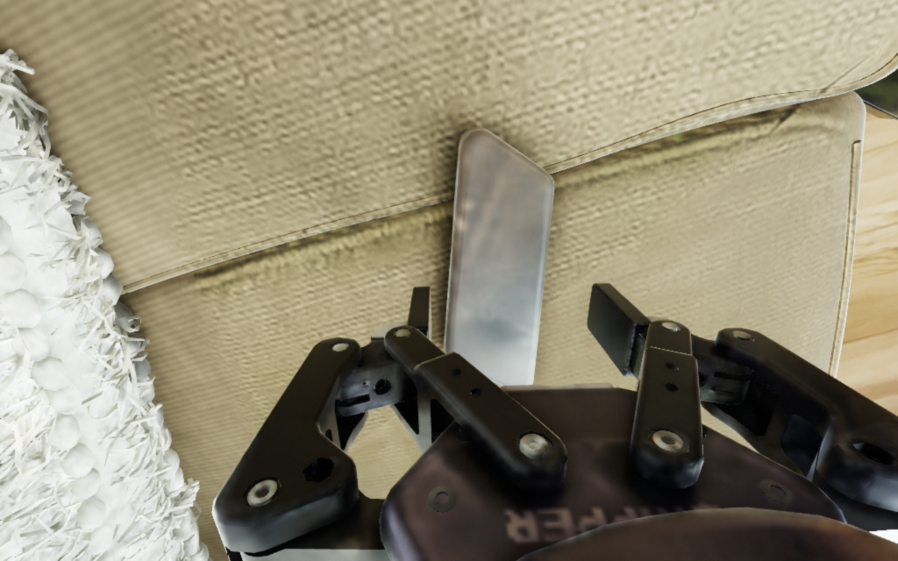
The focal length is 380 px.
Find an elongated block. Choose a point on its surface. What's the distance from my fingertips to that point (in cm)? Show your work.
Where the fingertips would meet: at (507, 297), depth ≈ 17.2 cm
Elongated block: at (496, 309), depth ≈ 19.0 cm
Ahead = object depth - fingertip depth = 19.0 - 17.2 = 1.8 cm
Right of the fingertips ≈ -0.2 cm
Down from the fingertips ≈ 0.7 cm
Straight-line distance = √(ahead² + right² + down²) = √(1.8² + (-0.2)² + 0.7²) = 1.9 cm
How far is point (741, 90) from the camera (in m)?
0.17
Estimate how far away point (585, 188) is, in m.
0.18
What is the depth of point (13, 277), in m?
0.14
